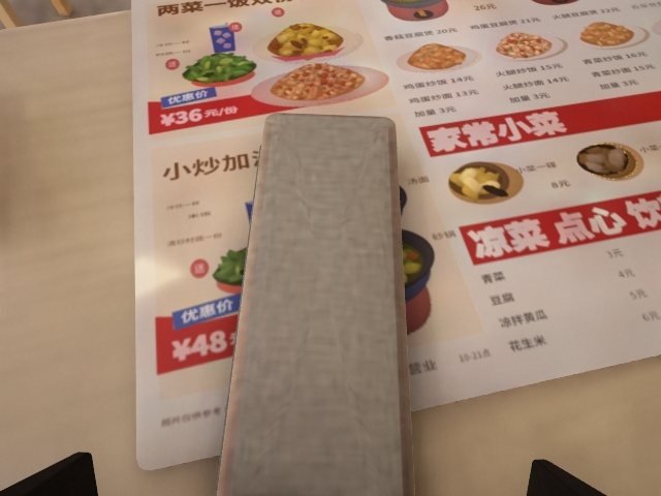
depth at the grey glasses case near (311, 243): 16.6 centimetres
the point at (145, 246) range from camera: 19.4 centimetres
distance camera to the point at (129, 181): 21.1 centimetres
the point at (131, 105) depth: 23.3 centimetres
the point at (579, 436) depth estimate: 16.3 centimetres
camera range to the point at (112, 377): 16.9 centimetres
